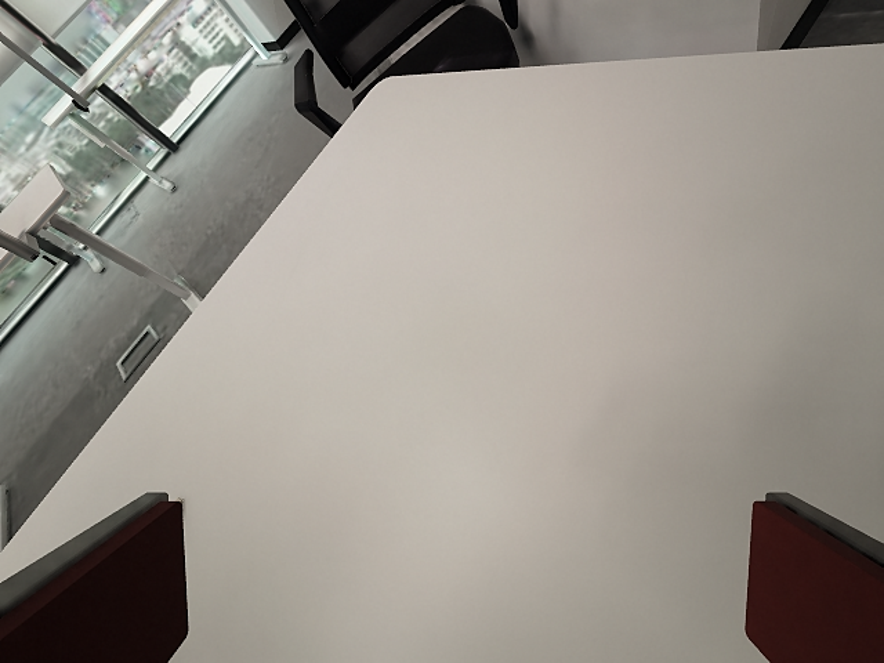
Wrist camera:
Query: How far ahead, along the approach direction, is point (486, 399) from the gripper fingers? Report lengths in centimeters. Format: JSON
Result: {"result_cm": 24.7}
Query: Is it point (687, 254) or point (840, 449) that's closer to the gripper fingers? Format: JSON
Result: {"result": "point (840, 449)"}
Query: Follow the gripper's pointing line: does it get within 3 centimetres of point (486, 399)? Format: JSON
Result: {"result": false}
